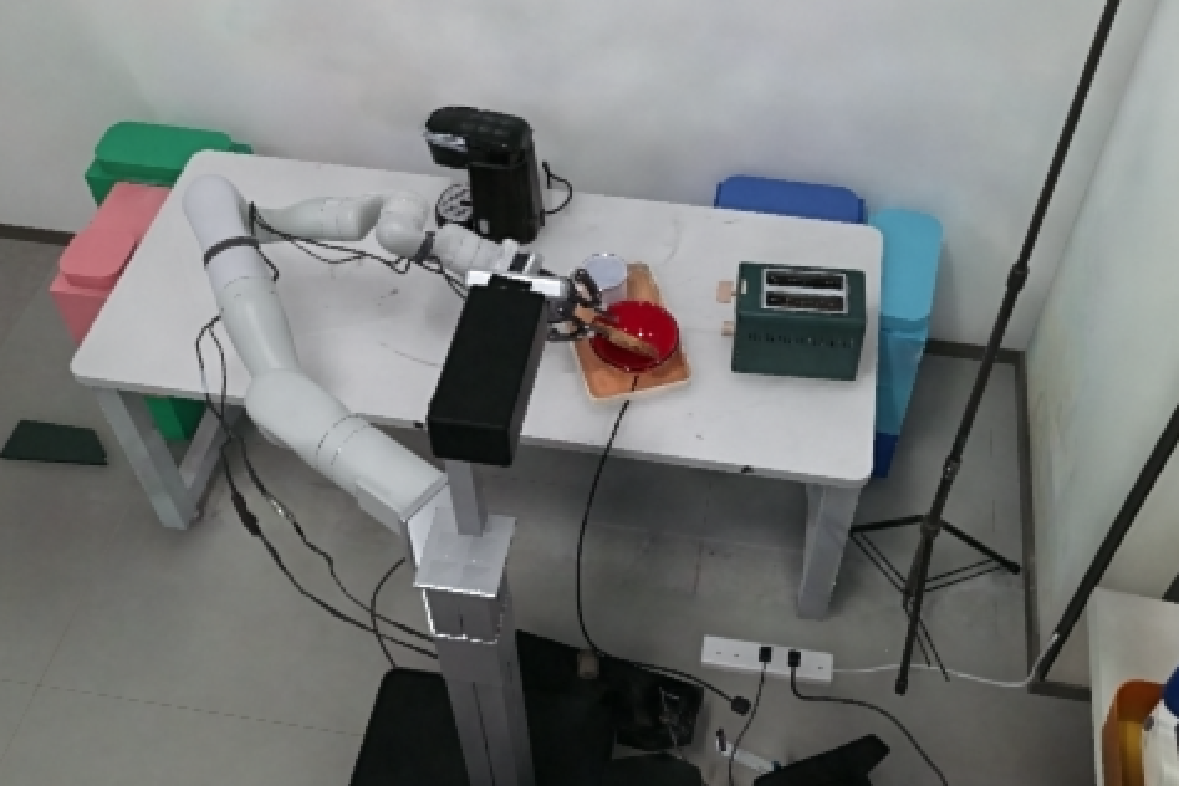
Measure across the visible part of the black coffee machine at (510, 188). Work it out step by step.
Real size: about 27.9 cm
Opposite edges: (469, 107), (535, 238)
Apparent size = sqrt((535 - 469)^2 + (238 - 107)^2) = 147 px
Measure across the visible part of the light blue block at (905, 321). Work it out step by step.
Real size: about 35.8 cm
Opposite edges: (905, 212), (905, 390)
Apparent size = 390 - 212 = 178 px
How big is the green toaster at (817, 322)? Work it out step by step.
Real size: about 21.7 cm
Opposite edges: (734, 316), (865, 326)
Apparent size = sqrt((865 - 734)^2 + (326 - 316)^2) = 131 px
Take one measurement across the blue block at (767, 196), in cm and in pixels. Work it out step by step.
Real size: about 29.6 cm
Opposite edges: (716, 190), (862, 207)
Apparent size = sqrt((862 - 716)^2 + (207 - 190)^2) = 147 px
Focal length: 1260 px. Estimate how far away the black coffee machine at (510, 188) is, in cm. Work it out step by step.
Depth = focal length * real size / apparent size = 1260 * 27.9 / 147 = 239.1 cm
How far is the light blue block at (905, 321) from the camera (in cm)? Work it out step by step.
Depth = focal length * real size / apparent size = 1260 * 35.8 / 178 = 253.4 cm
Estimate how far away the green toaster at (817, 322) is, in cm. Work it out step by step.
Depth = focal length * real size / apparent size = 1260 * 21.7 / 131 = 208.7 cm
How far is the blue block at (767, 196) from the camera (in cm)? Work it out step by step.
Depth = focal length * real size / apparent size = 1260 * 29.6 / 147 = 253.7 cm
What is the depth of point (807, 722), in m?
2.356
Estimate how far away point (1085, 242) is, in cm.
245.9
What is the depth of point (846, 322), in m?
2.094
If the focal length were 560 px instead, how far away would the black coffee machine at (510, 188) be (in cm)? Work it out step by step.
Depth = focal length * real size / apparent size = 560 * 27.9 / 147 = 106.3 cm
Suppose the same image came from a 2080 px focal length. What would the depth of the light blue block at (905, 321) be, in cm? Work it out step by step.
Depth = focal length * real size / apparent size = 2080 * 35.8 / 178 = 418.3 cm
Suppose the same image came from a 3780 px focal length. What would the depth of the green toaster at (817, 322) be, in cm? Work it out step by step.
Depth = focal length * real size / apparent size = 3780 * 21.7 / 131 = 626.2 cm
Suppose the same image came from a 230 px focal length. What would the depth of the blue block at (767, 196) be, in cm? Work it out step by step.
Depth = focal length * real size / apparent size = 230 * 29.6 / 147 = 46.3 cm
